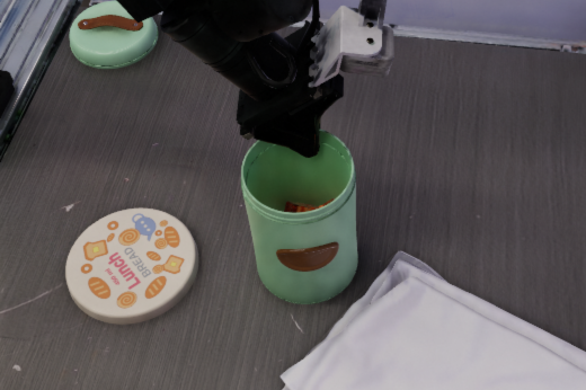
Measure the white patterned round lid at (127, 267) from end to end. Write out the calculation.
True size ≈ 13.3 cm
Edges: (71, 296), (191, 236)
Size in the image = √((191 - 71)² + (296 - 236)²) = 134 px
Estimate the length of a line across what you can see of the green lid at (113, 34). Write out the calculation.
True size ≈ 10.9 cm
Edges: (69, 34), (157, 34)
Size in the image = 157 - 69 = 88 px
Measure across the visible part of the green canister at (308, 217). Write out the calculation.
True size ≈ 10.2 cm
Edges: (250, 228), (356, 209)
Size in the image = √((356 - 250)² + (228 - 209)²) = 108 px
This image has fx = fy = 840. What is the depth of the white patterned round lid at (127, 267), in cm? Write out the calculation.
Distance = focal length · true size / size in the image = 840 · 13.3 / 134 = 83.4 cm
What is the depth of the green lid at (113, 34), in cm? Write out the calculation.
Distance = focal length · true size / size in the image = 840 · 10.9 / 88 = 104.0 cm
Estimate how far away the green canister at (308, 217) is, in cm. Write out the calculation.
Distance = focal length · true size / size in the image = 840 · 10.2 / 108 = 79.3 cm
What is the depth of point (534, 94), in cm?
103.1
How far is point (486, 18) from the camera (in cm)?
114.0
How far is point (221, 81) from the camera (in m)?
1.044
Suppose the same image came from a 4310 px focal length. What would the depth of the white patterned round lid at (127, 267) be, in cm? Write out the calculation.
Distance = focal length · true size / size in the image = 4310 · 13.3 / 134 = 427.8 cm
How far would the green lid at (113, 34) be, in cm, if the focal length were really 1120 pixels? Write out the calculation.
Distance = focal length · true size / size in the image = 1120 · 10.9 / 88 = 138.7 cm
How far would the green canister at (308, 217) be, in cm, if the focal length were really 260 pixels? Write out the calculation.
Distance = focal length · true size / size in the image = 260 · 10.2 / 108 = 24.6 cm
